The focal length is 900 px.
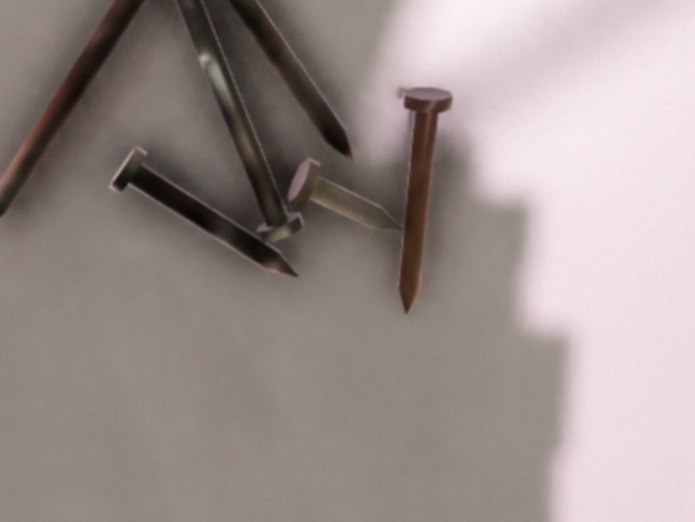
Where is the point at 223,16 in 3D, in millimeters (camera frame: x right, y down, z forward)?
(-15, -29, 107)

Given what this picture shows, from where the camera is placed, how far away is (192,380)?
0.407 ft

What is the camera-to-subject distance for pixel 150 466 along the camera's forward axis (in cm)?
12.9

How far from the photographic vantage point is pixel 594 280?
0.12m

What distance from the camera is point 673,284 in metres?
0.12

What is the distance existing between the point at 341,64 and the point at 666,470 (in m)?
0.07

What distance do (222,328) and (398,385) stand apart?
0.03 m

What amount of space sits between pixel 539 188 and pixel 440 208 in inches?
0.50

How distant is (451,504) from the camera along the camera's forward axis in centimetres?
13.2

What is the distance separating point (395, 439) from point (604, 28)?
0.06 meters

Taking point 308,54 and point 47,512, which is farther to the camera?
point 47,512

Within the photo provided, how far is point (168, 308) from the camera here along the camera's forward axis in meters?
0.12

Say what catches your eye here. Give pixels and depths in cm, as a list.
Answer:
- loose nail (413, 234): 11.4 cm

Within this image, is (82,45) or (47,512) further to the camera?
(47,512)

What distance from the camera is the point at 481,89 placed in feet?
0.36

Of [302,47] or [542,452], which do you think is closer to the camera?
[302,47]

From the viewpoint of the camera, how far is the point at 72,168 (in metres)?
0.11

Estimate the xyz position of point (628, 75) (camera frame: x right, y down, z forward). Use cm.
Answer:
(3.4, -2.3, 11.0)
